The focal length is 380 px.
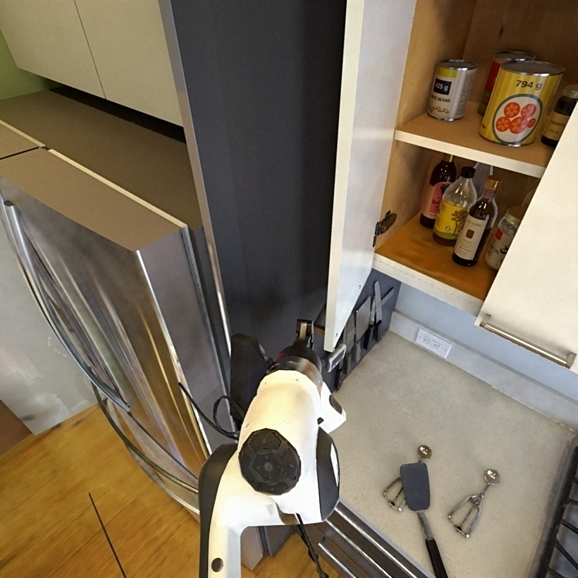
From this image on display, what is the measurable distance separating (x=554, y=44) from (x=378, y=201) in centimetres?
44.9

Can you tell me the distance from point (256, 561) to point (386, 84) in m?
1.85

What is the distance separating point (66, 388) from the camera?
2.08 metres

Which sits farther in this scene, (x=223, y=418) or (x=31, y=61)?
(x=31, y=61)

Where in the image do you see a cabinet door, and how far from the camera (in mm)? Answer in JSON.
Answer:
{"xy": [364, 114], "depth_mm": 517}

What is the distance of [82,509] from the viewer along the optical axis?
1.85 m

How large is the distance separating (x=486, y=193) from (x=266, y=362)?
60.6 centimetres

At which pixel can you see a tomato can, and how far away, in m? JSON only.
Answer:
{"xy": [524, 114], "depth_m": 0.653}

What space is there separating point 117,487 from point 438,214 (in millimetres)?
1997

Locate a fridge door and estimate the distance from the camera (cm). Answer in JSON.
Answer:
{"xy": [126, 306], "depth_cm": 61.3}

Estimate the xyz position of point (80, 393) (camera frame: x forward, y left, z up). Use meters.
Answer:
(2.163, 1.199, -0.600)

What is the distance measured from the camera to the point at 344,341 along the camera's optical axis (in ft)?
3.66

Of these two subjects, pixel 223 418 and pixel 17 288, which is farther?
pixel 17 288

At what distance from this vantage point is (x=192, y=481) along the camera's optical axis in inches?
47.20

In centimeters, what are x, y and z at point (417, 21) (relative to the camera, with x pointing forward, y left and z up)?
(64.8, -22.3, 46.3)

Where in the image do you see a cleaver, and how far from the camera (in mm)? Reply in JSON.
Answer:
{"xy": [364, 312], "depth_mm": 1146}

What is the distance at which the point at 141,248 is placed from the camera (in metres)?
0.48

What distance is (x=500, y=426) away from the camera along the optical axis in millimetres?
1193

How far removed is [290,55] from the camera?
48.8cm

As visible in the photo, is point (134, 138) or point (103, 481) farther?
point (103, 481)

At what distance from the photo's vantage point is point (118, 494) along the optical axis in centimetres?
190.1

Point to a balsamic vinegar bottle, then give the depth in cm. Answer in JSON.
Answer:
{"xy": [471, 244], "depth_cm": 86.9}
